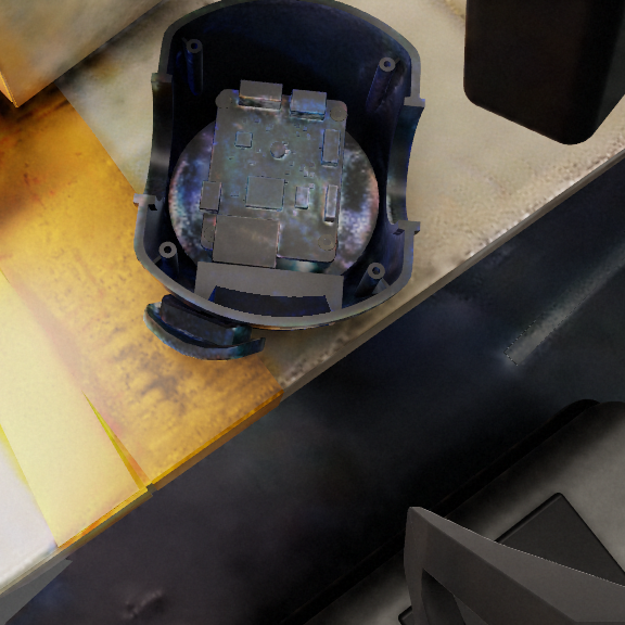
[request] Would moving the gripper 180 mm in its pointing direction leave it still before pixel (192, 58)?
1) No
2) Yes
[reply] 1) No
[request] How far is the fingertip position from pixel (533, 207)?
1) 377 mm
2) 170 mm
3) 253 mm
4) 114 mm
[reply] 2) 170 mm
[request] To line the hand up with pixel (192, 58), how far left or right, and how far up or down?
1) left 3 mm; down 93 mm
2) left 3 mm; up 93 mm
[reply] 2) left 3 mm; up 93 mm
